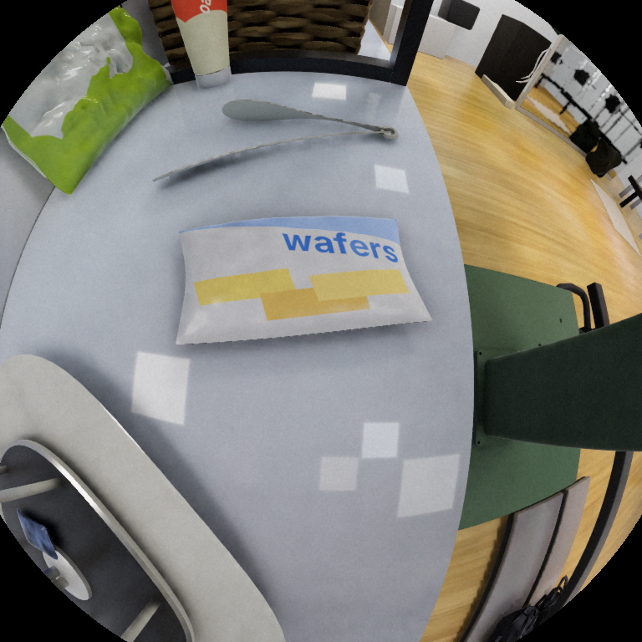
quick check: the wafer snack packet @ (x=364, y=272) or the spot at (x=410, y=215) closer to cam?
wafer snack packet @ (x=364, y=272)
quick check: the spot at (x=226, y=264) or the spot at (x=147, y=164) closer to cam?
spot at (x=226, y=264)
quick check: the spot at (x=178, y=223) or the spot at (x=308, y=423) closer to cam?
spot at (x=308, y=423)
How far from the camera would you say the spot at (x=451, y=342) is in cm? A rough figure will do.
12
